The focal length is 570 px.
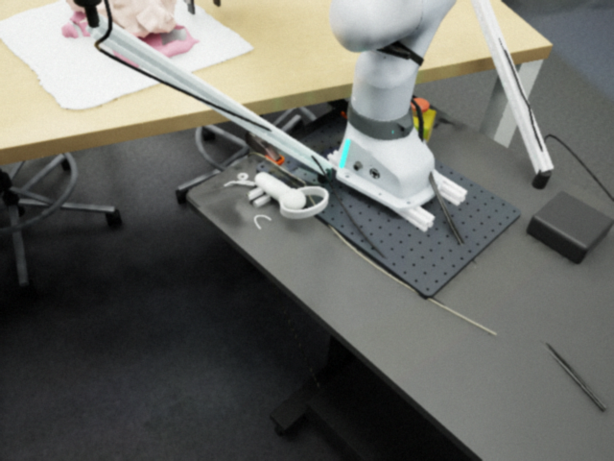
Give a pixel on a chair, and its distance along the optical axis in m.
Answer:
(114, 217), 2.170 m

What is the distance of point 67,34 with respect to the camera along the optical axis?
4.011 feet

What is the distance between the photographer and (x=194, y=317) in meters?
1.947

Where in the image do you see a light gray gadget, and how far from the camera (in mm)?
(281, 191), 1096 mm

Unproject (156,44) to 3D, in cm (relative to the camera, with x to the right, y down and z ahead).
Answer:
(-31.7, -39.2, 120.8)

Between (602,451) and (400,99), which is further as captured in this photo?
(400,99)

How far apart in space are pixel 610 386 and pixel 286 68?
0.840m

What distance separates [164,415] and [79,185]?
109.4cm

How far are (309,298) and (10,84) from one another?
0.725 metres

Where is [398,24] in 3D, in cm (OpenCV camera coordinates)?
(14.0, -31.5, 87.5)

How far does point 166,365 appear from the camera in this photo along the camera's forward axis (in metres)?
1.824

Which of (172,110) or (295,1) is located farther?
(295,1)

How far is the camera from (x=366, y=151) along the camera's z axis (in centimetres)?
107.2

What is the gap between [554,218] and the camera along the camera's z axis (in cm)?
106.5

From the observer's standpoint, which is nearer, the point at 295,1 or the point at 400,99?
the point at 400,99

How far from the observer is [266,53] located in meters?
1.240

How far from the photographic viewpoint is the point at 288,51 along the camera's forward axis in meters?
1.249

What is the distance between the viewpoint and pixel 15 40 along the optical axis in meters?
1.219

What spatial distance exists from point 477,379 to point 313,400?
759 mm
